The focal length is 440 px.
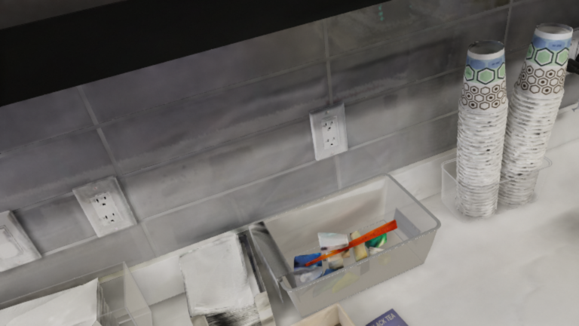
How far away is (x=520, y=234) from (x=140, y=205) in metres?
0.78

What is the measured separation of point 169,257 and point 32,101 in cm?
38.7

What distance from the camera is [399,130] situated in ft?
3.08

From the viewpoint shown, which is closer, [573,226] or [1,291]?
[1,291]

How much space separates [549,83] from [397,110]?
0.928 ft

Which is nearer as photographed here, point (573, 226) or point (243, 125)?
point (243, 125)

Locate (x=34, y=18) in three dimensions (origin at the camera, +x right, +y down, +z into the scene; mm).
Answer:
(-183, -103, 314)

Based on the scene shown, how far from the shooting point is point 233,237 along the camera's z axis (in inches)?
33.95

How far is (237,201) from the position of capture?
34.59 inches

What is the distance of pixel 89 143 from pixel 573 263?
0.92m

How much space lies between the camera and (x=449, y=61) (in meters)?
0.89

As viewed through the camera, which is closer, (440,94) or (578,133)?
(440,94)

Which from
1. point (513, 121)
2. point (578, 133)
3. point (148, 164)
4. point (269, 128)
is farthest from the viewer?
point (578, 133)

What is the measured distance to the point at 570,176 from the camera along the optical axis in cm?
105.3

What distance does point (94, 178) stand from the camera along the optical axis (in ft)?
2.44

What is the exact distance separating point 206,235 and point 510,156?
67.0cm

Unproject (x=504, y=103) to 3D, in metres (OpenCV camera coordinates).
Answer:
(0.406, -0.113, 0.825)

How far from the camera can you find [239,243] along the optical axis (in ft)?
2.81

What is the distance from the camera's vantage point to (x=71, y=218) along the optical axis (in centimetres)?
76.7

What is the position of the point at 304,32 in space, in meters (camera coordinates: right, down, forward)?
(0.025, -0.223, 0.745)

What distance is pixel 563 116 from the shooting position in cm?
109.5

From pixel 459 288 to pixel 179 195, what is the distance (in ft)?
1.86

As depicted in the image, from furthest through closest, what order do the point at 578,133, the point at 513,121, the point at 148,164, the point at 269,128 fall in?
1. the point at 578,133
2. the point at 513,121
3. the point at 269,128
4. the point at 148,164
